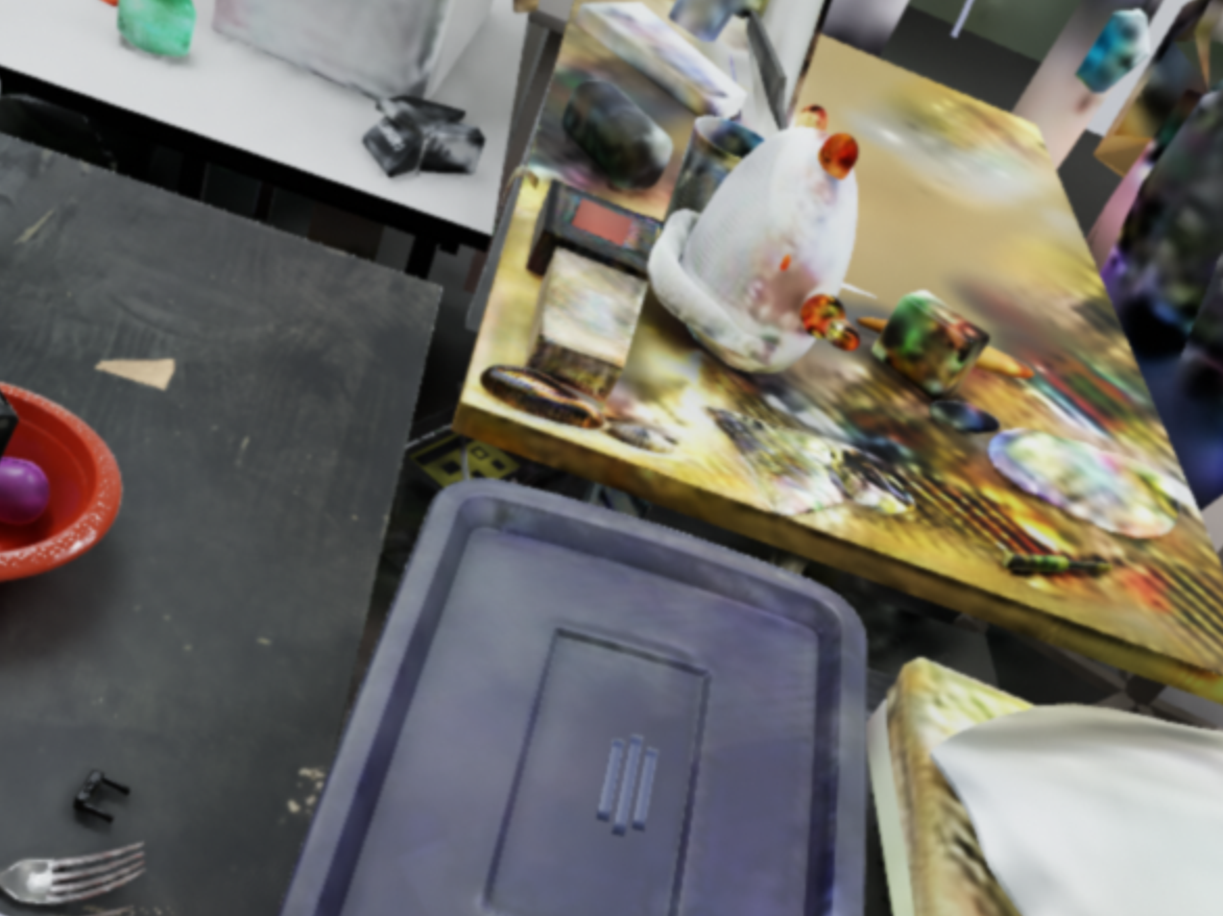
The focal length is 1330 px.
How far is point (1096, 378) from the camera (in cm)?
152.7
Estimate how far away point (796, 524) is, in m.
1.090
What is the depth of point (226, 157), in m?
1.404
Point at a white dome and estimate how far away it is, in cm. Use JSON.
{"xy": [783, 228], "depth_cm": 111.4}
